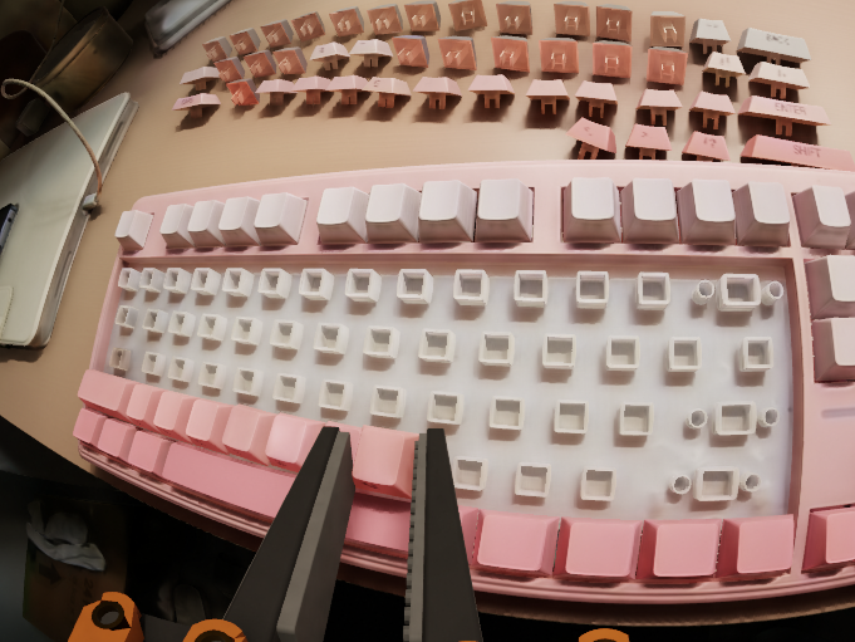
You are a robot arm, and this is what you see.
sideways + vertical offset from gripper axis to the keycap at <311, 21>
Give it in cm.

left 6.7 and up 17.4

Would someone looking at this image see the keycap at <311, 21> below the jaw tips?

no

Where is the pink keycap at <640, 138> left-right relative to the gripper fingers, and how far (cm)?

right 9.3

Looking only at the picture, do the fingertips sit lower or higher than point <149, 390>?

lower

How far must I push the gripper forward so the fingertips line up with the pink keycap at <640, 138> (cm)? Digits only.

7.0

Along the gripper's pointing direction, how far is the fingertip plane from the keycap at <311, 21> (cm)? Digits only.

20.3

